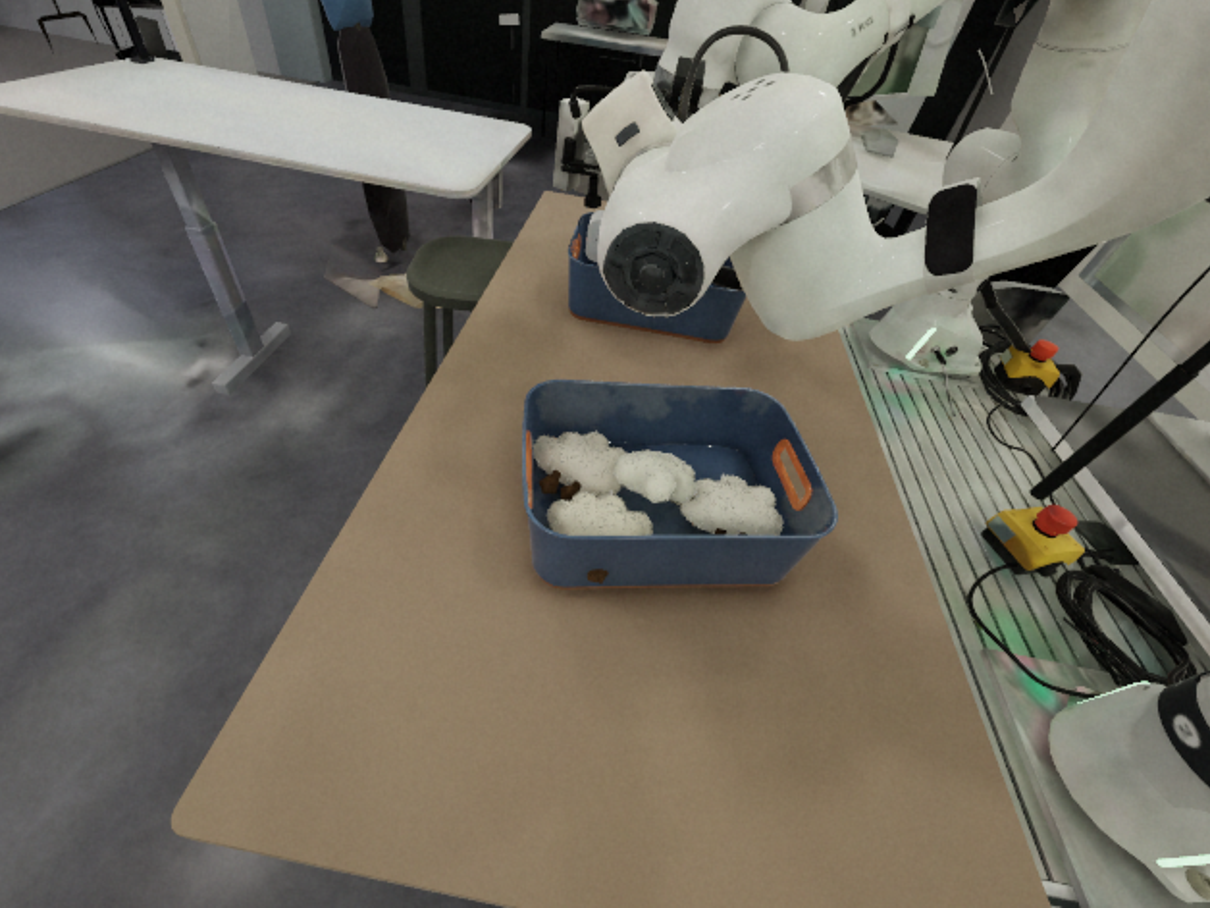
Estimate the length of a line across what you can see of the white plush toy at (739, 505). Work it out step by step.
True size: about 9.6 cm
Opposite edges: (682, 505), (774, 505)
Apparent size = 774 - 682 = 92 px
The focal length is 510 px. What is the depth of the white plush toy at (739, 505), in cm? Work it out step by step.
Depth = focal length * true size / apparent size = 510 * 9.6 / 92 = 53.2 cm
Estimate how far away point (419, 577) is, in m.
0.473
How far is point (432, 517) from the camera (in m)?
0.520
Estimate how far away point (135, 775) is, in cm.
104.8
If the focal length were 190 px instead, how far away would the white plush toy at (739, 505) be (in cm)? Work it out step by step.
Depth = focal length * true size / apparent size = 190 * 9.6 / 92 = 19.8 cm
